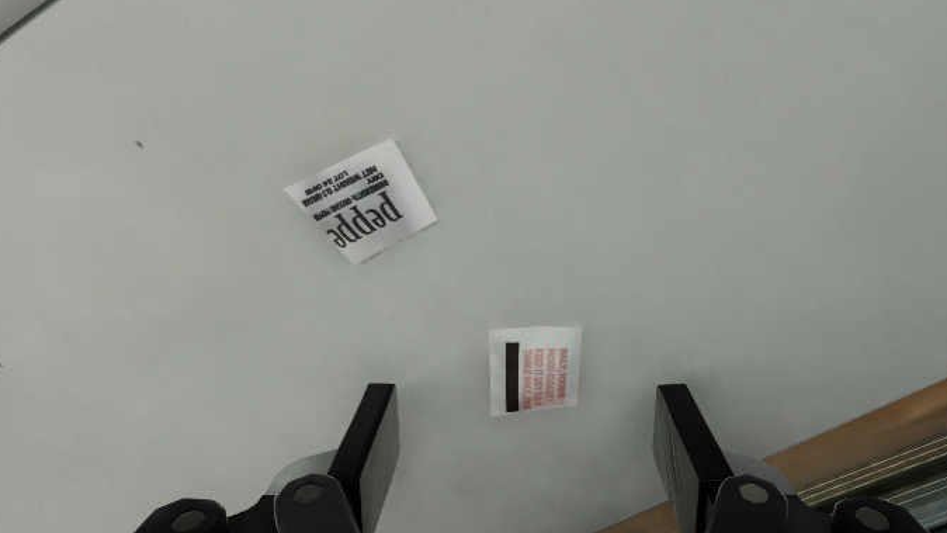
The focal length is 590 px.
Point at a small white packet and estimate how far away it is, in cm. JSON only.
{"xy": [388, 213], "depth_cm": 14.7}
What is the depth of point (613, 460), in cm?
18.1
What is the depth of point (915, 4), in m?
0.135
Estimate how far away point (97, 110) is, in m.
0.139
